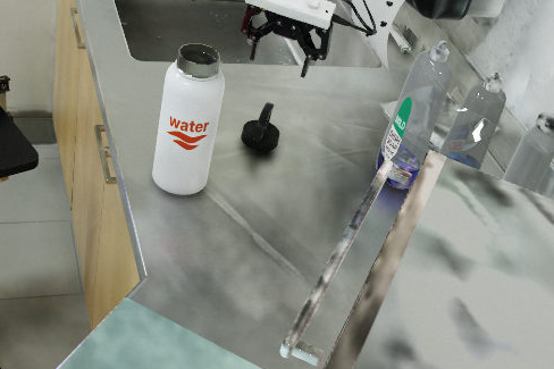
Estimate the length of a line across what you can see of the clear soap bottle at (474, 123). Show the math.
Actual size ≈ 7.2 cm
Edge pixels: (456, 116), (494, 131)
Apparent size = sqrt((494 - 456)^2 + (131 - 116)^2) = 41 px
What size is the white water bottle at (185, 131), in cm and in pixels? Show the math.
Actual size ≈ 24.3 cm
Edge pixels: (174, 193), (202, 44)
Apparent size = sqrt((202 - 174)^2 + (193 - 44)^2) = 152 px
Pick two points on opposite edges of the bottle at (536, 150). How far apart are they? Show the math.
Actual size ≈ 5.8 cm
Edge pixels: (520, 142), (552, 158)
Apparent size = sqrt((552 - 520)^2 + (158 - 142)^2) = 36 px
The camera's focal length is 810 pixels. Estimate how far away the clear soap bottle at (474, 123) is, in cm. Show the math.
Depth = focal length * actual size / apparent size = 810 * 7.2 / 41 = 142.2 cm
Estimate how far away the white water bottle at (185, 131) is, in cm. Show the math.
Depth = focal length * actual size / apparent size = 810 * 24.3 / 152 = 129.5 cm
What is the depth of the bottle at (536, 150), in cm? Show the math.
Depth = focal length * actual size / apparent size = 810 * 5.8 / 36 = 130.5 cm
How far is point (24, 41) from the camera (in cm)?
245.7
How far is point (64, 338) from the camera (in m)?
2.132
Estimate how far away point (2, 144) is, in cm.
151.2
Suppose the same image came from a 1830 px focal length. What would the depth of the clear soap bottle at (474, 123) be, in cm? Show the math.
Depth = focal length * actual size / apparent size = 1830 * 7.2 / 41 = 321.4 cm
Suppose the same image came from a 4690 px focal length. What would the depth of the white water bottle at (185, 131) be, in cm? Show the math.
Depth = focal length * actual size / apparent size = 4690 * 24.3 / 152 = 749.8 cm
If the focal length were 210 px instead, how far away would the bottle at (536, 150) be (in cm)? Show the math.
Depth = focal length * actual size / apparent size = 210 * 5.8 / 36 = 33.8 cm
